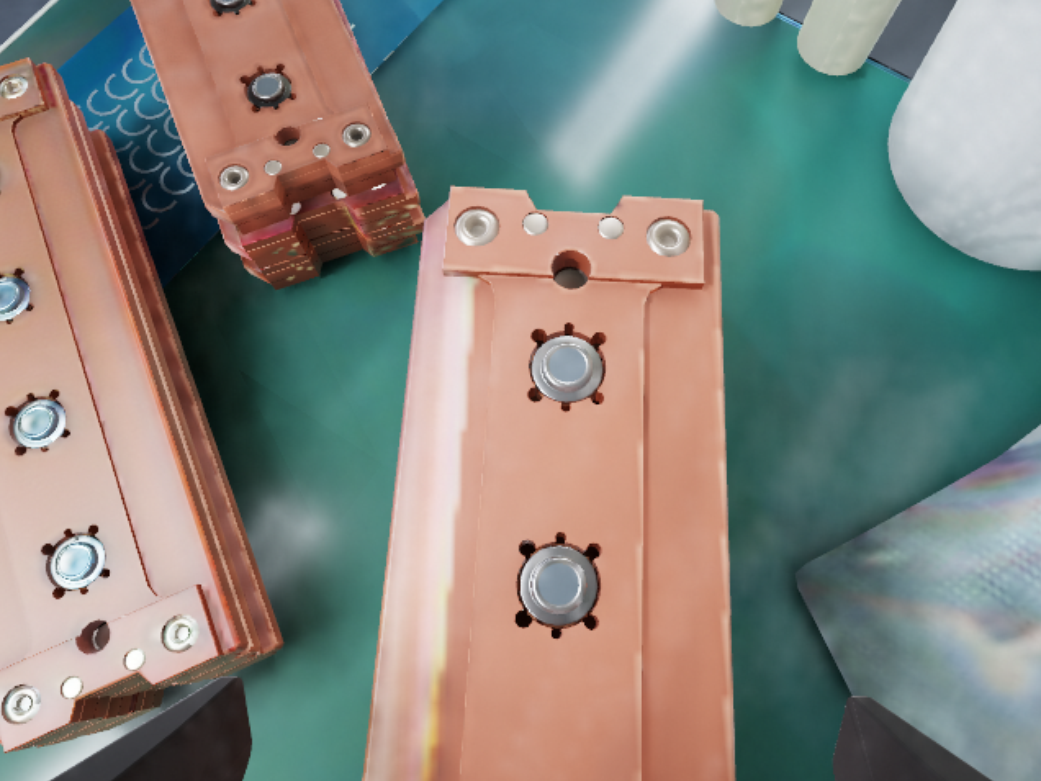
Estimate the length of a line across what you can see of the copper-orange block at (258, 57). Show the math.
Real span ≈ 6.0 cm
Opposite edges: (163, 92), (345, 26)
Span in the image = √((345 - 163)² + (92 - 26)²) = 194 px
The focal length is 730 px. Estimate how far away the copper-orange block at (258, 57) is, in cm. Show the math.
Depth = focal length · real span / span in the image = 730 · 6.0 / 194 = 22.6 cm
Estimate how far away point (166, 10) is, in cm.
23.5
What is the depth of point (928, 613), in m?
0.216
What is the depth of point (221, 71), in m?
0.227
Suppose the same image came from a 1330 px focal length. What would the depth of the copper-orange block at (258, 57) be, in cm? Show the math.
Depth = focal length · real span / span in the image = 1330 · 6.0 / 194 = 41.1 cm
